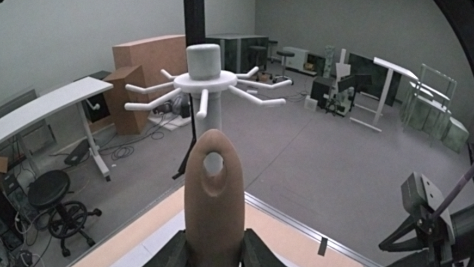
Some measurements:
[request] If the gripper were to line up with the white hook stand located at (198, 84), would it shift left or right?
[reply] left
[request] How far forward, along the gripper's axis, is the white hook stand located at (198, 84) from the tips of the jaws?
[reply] 5.2 cm
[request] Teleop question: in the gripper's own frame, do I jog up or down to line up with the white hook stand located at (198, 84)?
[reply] up
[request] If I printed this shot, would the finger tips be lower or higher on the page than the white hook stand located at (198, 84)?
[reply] lower
